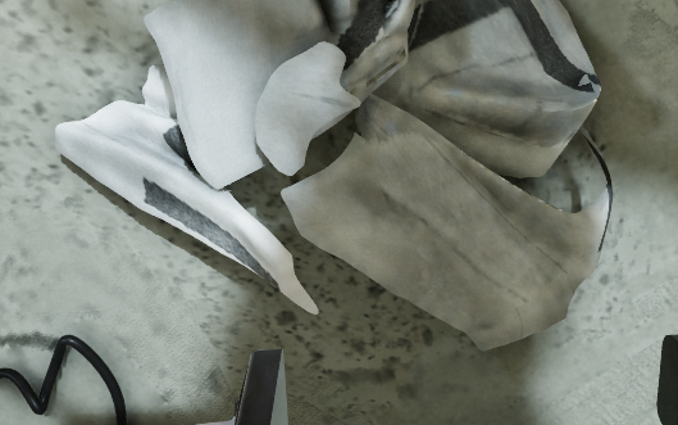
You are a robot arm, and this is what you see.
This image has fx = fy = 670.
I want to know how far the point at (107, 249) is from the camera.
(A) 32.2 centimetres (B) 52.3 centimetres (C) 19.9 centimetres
(A)

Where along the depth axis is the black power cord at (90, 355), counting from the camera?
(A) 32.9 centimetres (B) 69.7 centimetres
(A)

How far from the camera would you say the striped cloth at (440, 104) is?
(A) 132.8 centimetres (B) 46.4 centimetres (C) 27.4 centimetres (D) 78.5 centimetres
(C)

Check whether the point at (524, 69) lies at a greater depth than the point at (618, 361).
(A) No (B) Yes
(A)

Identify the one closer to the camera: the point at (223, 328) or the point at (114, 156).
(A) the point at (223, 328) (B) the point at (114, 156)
(B)

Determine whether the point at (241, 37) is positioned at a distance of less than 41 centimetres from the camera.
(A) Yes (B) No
(A)

